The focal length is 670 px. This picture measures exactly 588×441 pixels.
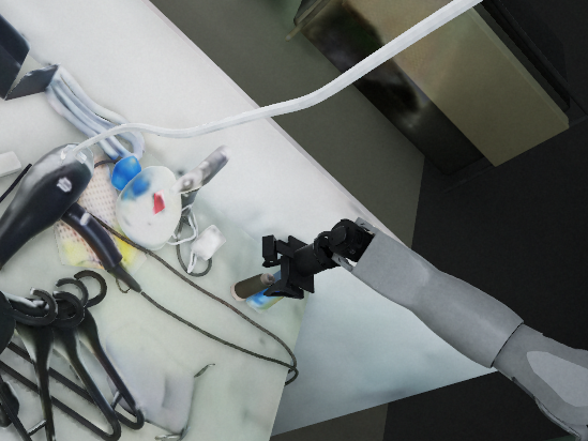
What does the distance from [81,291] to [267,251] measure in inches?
13.27

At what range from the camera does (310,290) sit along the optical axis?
4.223ft

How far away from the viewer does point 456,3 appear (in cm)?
32.9

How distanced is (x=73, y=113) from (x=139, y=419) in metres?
0.59

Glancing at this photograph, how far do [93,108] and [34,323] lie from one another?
488mm

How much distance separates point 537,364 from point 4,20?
1060 mm

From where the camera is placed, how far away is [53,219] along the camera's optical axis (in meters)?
1.11

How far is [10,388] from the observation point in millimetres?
973

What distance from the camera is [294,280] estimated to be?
49.61 inches

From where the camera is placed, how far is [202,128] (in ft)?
1.71

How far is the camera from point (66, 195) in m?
1.12

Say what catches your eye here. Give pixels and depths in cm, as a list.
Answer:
- dark thread cone (256, 283): 135.1 cm
- small black container (4, 48): 115.4 cm
- black hair dryer (39, 192): 109.4 cm

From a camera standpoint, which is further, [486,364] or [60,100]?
[60,100]

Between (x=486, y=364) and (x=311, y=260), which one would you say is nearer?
(x=486, y=364)

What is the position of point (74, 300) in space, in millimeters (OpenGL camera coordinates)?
(-368, -134, -1101)

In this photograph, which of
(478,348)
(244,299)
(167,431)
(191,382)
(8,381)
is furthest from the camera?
(244,299)

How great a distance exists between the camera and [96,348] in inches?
43.65

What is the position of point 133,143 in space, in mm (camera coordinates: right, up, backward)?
(-326, 155, -1346)
